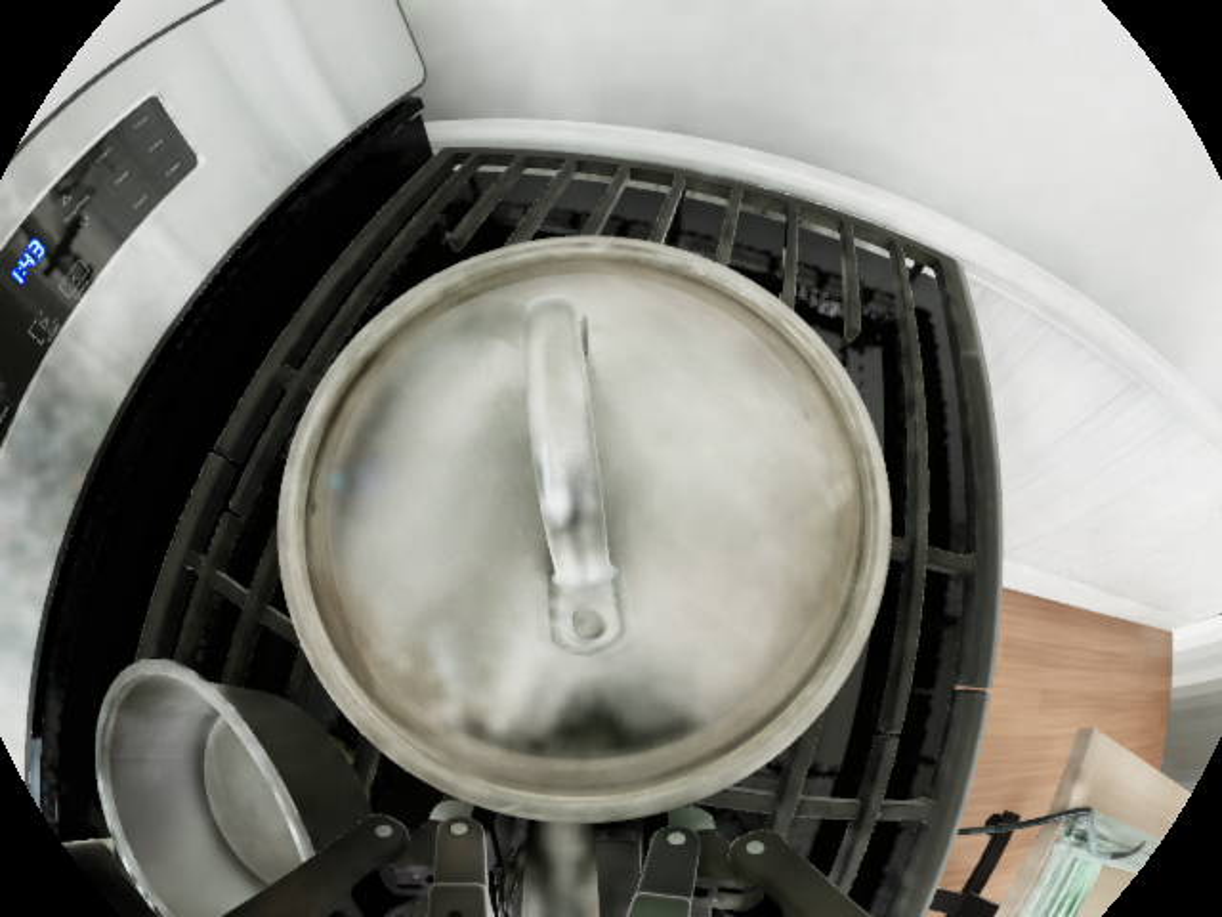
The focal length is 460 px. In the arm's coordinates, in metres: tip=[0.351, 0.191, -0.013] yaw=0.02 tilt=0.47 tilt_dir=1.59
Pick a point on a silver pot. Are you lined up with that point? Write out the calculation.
Silver pot: pixel (736, 291)
Spot straight below the gripper: (586, 740)
Gap right in the picture ~ 0.057 m
Gap up in the picture ~ 0.161 m
Picture right, in the arm's axes = (cos(yaw), sin(yaw)) = (cos(0.02), sin(0.02)) = (1.000, 0.020)
Picture up, in the arm's axes = (-sin(yaw), cos(yaw)) = (-0.020, 1.000)
Move = gap right * picture right + gap up * picture up = 0.057 * (1.000, 0.020) + 0.161 * (-0.020, 1.000) = (0.054, 0.162) m
New position = tip + move = (0.351, 0.191) + (0.054, 0.162) = (0.405, 0.353) m
Length of the move = sqrt(0.054**2 + 0.162**2) = 0.171 m
Lined up (within 0.02 m)? 0.171 >= 0.02, so no
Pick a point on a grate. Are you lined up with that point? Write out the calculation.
Grate: pixel (978, 608)
Spot straight below the gripper: (586, 740)
Gap right in the picture ~ 0.225 m
Gap up in the picture ~ 0.043 m
Picture right, in the arm's axes = (cos(yaw), sin(yaw)) = (cos(0.02), sin(0.02)) = (1.000, 0.020)
Picture up, in the arm's axes = (-sin(yaw), cos(yaw)) = (-0.020, 1.000)
Move = gap right * picture right + gap up * picture up = 0.225 * (1.000, 0.020) + 0.043 * (-0.020, 1.000) = (0.224, 0.048) m
New position = tip + move = (0.351, 0.191) + (0.224, 0.048) = (0.575, 0.239) m
Length of the move = sqrt(0.224**2 + 0.048**2) = 0.229 m
Lined up (within 0.02 m)? 0.229 >= 0.02, so no
